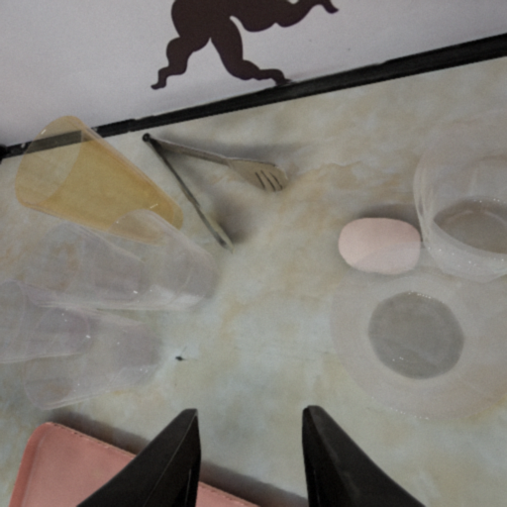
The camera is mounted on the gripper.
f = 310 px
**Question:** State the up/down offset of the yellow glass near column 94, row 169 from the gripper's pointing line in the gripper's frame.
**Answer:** 2.9 inches up

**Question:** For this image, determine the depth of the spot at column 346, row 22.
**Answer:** 11.9 inches

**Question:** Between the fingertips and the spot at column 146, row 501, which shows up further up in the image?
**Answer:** the fingertips

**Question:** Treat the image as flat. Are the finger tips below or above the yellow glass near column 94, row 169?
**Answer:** below

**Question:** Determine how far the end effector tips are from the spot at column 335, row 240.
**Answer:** 8.2 inches

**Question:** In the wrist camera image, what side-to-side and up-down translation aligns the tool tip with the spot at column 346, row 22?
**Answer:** 3.6 inches to the right, then 8.5 inches up

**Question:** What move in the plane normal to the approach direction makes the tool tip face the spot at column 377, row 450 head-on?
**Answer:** 3.5 inches to the right, then 4.6 inches down

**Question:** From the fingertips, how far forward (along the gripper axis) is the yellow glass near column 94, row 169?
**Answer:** 7.1 inches

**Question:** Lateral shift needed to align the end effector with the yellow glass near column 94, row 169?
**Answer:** 4.9 inches to the left

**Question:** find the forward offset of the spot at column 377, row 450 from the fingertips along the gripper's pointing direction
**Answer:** 4.0 inches

